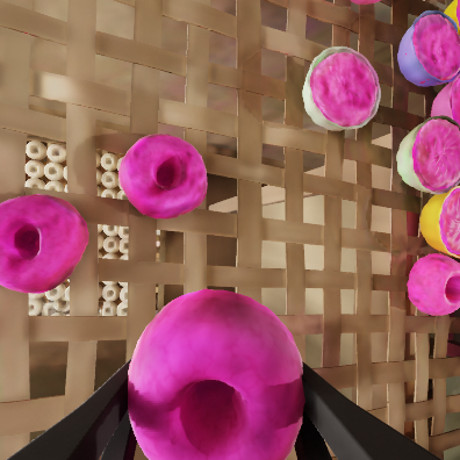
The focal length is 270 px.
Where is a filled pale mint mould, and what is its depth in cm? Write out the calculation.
Location: (313, 108)
Opposite edges: (335, 46), (346, 130)
Size in pixels = sqrt((346 - 335)**2 + (130 - 46)**2) = 85 px
Real size ~ 6.5 cm
Distance from the camera = focal length * real size / size in pixels = 270 * 6.5 / 85 = 20.6 cm
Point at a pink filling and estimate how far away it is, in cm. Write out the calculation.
Location: (435, 139)
Opposite edges: (439, 118), (439, 189)
Size in pixels = 189 - 118 = 71 px
Real size ~ 5.9 cm
Distance from the camera = focal length * real size / size in pixels = 270 * 5.9 / 71 = 22.4 cm
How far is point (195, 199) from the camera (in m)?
0.184
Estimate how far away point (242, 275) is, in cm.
21.0
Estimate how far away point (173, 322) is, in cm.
7.9
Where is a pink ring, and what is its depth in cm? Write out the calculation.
Location: (15, 236)
Opposite edges: (30, 195), (30, 292)
Size in pixels = 292 - 195 = 97 px
Real size ~ 5.7 cm
Distance from the camera = focal length * real size / size in pixels = 270 * 5.7 / 97 = 15.9 cm
